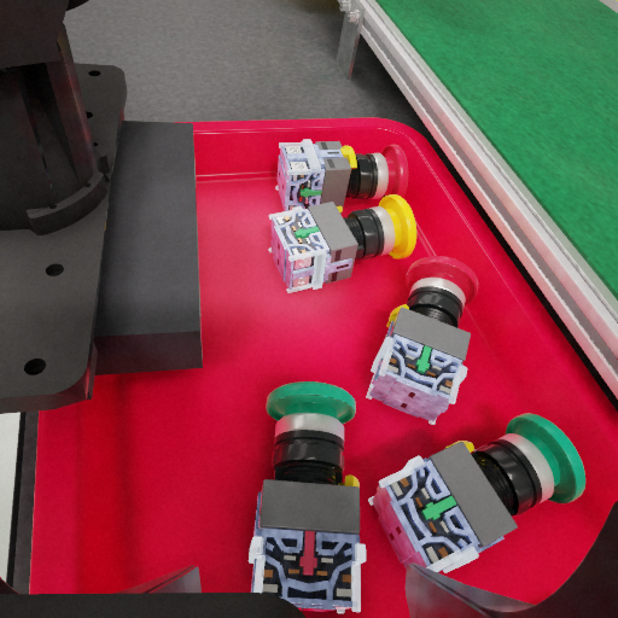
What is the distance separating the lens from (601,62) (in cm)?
38.3

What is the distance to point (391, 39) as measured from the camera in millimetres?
363

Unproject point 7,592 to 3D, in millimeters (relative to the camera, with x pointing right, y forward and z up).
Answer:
(-39, 62, -37)

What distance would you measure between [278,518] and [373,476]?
60 millimetres

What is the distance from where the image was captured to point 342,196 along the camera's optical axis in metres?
0.303

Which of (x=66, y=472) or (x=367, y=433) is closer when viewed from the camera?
(x=66, y=472)

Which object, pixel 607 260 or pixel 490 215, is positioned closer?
pixel 607 260

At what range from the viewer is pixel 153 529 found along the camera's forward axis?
18.7cm

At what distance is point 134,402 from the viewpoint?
218 millimetres

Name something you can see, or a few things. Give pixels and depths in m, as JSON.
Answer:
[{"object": "green button switch", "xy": [466, 513], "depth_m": 0.178}, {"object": "red button switch", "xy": [420, 350], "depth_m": 0.222}]

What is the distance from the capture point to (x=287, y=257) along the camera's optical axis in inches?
10.04

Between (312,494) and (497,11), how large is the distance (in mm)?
446

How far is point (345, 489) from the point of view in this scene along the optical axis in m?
0.176

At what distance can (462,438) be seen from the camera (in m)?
0.230

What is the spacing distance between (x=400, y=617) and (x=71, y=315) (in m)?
0.164

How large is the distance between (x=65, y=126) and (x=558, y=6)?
0.486 meters

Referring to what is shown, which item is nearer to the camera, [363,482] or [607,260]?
[363,482]

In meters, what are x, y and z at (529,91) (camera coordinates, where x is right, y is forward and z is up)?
(0.154, 0.332, 0.152)
